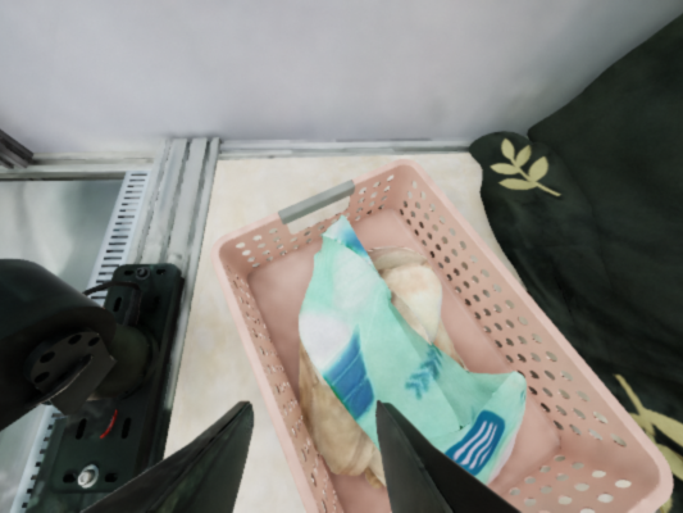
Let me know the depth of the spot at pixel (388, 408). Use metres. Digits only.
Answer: 0.104
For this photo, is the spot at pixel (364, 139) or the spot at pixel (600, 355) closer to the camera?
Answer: spot at pixel (600, 355)
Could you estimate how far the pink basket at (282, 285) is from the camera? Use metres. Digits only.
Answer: 0.285
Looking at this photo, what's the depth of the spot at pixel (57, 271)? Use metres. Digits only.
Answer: 0.322
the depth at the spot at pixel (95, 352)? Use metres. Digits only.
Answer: 0.163
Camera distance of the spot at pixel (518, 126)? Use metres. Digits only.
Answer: 0.408
